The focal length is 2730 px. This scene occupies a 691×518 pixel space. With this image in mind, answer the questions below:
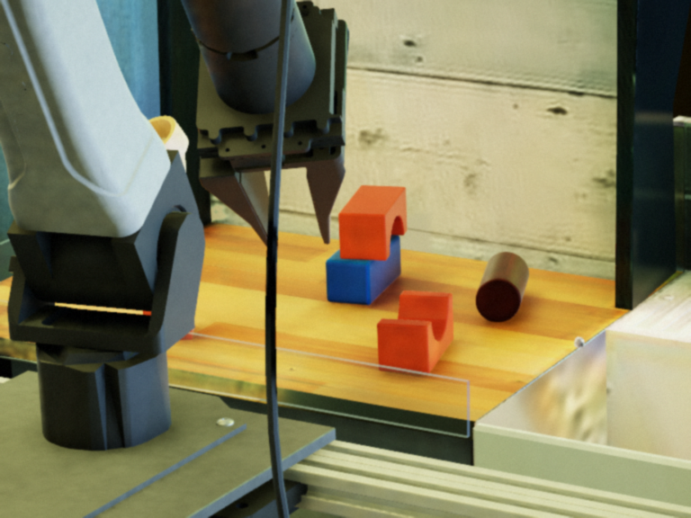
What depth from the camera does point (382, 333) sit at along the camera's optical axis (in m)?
1.575

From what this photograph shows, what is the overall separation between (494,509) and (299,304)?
48.2cm

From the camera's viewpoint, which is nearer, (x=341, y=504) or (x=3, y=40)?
(x=3, y=40)

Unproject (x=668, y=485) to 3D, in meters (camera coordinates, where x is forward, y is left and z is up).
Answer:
(1.447, -0.171, -0.120)

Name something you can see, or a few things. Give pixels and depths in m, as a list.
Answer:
- brown cylinder [507,270]: 1.664 m
- blue block [353,272]: 1.688 m
- red block [369,202]: 1.700 m

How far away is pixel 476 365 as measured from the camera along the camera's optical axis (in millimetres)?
1588

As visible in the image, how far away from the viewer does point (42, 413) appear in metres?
1.310

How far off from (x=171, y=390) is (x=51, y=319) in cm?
8.6

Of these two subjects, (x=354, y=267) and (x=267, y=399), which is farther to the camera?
(x=354, y=267)

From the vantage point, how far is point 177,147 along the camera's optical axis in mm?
1608

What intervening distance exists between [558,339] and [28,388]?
37.1cm

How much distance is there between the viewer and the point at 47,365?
1295 millimetres

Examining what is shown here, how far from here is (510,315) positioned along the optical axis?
1.652m

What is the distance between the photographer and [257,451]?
1294mm

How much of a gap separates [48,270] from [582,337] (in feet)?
1.435

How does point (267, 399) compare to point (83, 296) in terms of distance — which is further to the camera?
point (83, 296)

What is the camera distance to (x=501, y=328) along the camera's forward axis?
164.6 cm

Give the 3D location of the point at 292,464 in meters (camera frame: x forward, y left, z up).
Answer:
(1.290, 0.025, -0.097)
